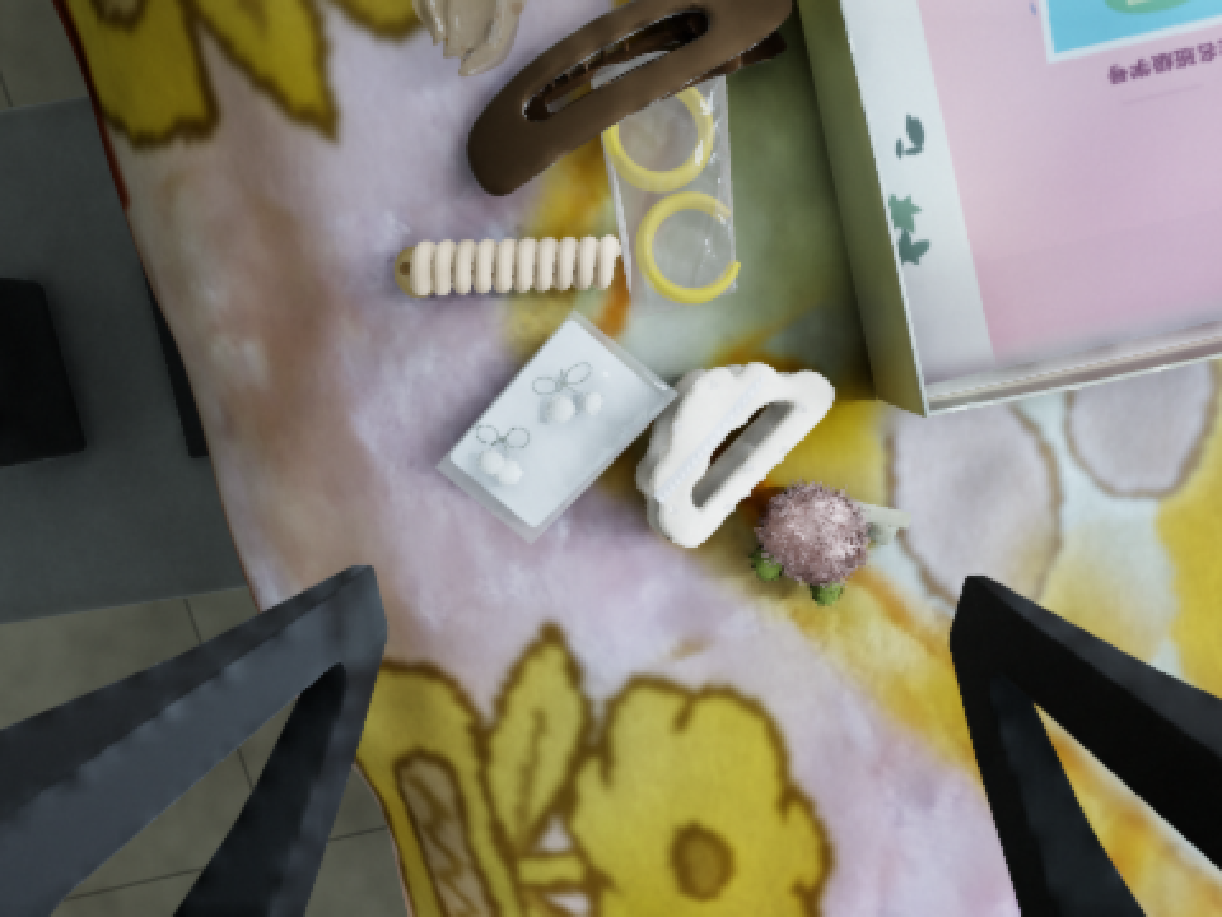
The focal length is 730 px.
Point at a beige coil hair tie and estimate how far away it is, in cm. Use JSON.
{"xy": [538, 268], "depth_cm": 23.8}
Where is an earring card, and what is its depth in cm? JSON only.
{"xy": [589, 411], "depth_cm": 24.5}
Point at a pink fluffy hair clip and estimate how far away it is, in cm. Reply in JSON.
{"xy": [828, 531], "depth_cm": 25.0}
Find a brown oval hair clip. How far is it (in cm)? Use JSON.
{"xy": [533, 143], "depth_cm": 22.9}
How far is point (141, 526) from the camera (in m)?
0.691
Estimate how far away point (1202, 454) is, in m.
0.278
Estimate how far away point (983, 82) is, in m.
0.251
